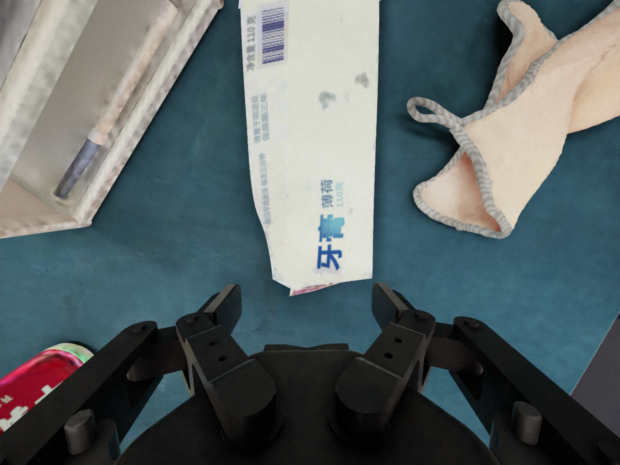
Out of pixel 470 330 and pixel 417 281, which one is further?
pixel 417 281

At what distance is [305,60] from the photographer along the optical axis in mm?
136

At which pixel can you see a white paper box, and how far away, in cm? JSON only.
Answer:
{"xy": [319, 63], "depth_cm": 13.7}

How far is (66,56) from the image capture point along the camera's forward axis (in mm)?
105

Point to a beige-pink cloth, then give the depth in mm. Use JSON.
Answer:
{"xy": [550, 107], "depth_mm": 133}

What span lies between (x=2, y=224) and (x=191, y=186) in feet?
0.355

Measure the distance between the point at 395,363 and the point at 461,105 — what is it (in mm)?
193

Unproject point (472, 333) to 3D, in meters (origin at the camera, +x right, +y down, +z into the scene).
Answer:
(0.063, 0.039, 0.084)

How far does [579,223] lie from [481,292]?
0.095 meters

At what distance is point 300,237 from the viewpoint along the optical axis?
6.07 inches

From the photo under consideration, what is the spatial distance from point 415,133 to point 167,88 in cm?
19.2

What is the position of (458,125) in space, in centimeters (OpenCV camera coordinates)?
(9.9, -7.2, 14.5)

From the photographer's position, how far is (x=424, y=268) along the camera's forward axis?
0.624ft

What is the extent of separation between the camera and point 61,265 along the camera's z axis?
0.639ft

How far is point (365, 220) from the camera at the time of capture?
0.506 feet

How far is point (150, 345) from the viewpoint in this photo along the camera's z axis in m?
0.086

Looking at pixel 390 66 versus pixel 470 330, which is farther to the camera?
pixel 390 66

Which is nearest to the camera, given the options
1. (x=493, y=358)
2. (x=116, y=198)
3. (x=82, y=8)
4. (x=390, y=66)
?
(x=493, y=358)

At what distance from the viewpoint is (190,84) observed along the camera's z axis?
0.545 ft
